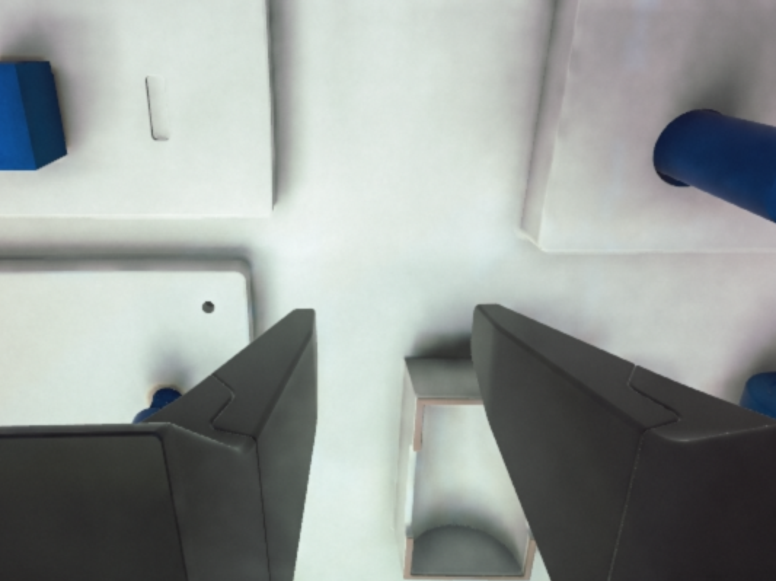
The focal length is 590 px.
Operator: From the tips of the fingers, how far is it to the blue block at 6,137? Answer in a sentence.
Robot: Measured at the fingertips, my distance to the blue block at 6,137 is 8.8cm.
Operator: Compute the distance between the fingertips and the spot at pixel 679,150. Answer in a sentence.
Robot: The Euclidean distance from the gripper fingertips to the spot at pixel 679,150 is 7.5cm.
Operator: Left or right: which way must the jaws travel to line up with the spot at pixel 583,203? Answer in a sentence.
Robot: Horizontally, the spot at pixel 583,203 is offset from the gripper to the right.
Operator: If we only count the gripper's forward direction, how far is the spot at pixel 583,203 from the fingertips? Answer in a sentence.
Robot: Only counting the approach direction, the spot at pixel 583,203 is forward of the fingertip plane by 3.6cm.
